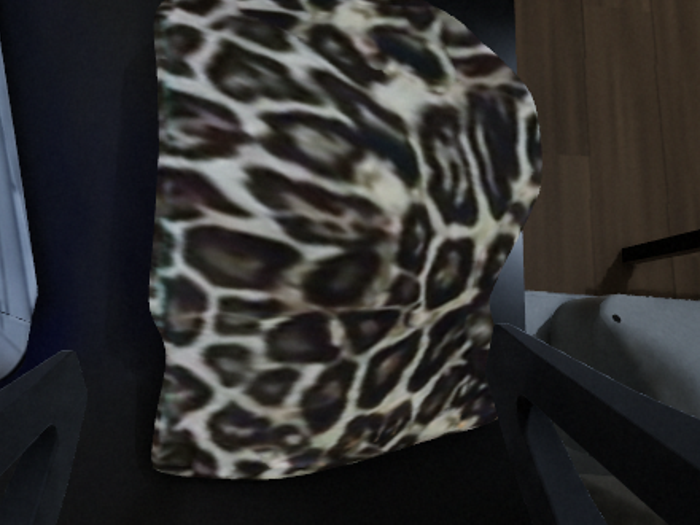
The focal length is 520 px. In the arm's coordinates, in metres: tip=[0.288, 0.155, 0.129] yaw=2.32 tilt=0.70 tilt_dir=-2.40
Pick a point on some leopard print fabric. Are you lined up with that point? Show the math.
Leopard print fabric: at (291, 276)
Going straight down, the gripper lands at: (286, 346)
Offset right in the picture ~ 0.003 m
Offset up in the picture ~ 0.026 m
Picture right, in the arm's axes = (cos(yaw), sin(yaw)) = (cos(2.32), sin(2.32)) = (-0.681, 0.732)
Picture up, in the arm's axes = (-sin(yaw), cos(yaw)) = (-0.732, -0.681)
Move = offset right * picture right + offset up * picture up = 0.003 * (-0.681, 0.732) + 0.026 * (-0.732, -0.681) = (-0.021, -0.016) m
New position = tip + move = (0.288, 0.155) + (-0.021, -0.016) = (0.267, 0.139) m
Distance to move = sqrt((-0.021)**2 + (-0.016)**2) = 0.026 m
Lined up (within 0.02 m)? 0.026 >= 0.02, so no
